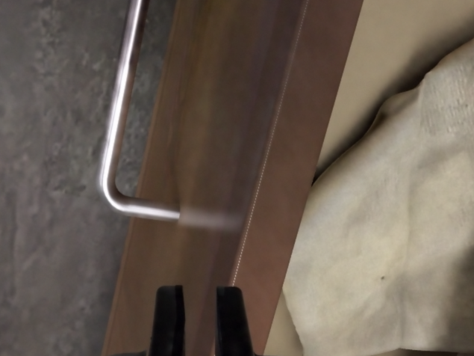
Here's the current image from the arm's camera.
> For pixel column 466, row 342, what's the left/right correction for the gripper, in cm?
14cm to the right
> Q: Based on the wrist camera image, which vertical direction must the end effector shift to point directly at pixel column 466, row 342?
down
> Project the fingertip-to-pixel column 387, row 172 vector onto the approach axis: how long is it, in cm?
15cm
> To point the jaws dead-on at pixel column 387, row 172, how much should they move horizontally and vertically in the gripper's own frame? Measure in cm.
9cm to the right, 1cm down
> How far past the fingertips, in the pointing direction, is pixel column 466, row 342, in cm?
15cm
